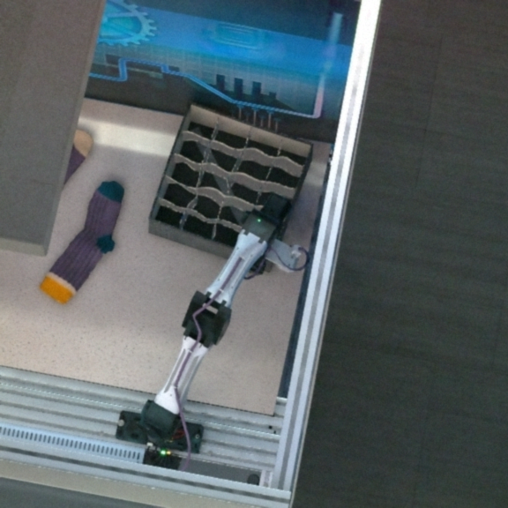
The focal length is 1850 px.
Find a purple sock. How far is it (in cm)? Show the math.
Location: (87, 240)
Edges: (57, 300), (123, 187)
Size in pixels = √((123 - 57)² + (300 - 187)²) = 131 px
Real size ≈ 32.1 cm
Distance = focal length × real size / size in pixels = 1850 × 32.1 / 131 = 453.3 cm
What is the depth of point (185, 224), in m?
4.499
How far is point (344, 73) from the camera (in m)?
4.175
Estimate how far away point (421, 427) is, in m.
5.203
